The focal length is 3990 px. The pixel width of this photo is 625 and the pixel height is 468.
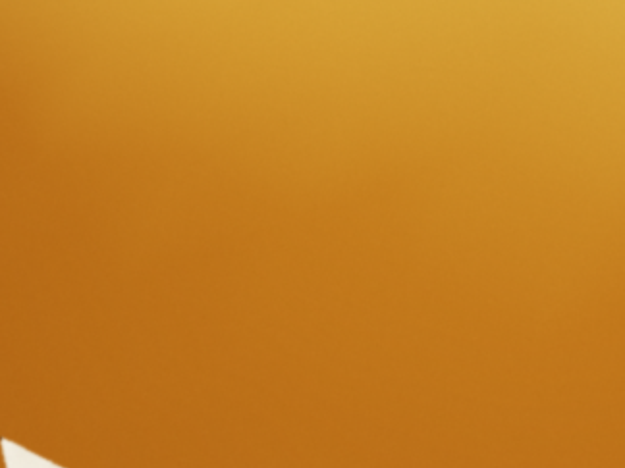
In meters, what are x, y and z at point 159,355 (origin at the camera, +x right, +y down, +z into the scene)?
(-0.030, 0.024, 0.793)

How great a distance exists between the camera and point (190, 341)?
79.5cm

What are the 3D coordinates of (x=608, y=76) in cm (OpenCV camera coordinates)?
(6.2, -3.3, 83.6)

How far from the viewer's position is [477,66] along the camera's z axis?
0.84 meters

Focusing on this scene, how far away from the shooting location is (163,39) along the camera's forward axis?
853 millimetres

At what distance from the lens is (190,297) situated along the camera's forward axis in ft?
2.63

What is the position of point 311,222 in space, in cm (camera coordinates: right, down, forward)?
(0.0, -0.2, 81.4)

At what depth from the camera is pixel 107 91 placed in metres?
0.84

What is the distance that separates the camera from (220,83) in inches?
33.17

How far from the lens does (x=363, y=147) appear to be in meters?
0.83

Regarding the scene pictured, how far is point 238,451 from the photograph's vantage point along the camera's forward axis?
775 mm

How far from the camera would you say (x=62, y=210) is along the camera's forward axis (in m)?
0.82

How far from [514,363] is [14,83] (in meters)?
0.13

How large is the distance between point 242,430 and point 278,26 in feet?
0.37

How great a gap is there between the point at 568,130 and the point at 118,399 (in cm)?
11.3
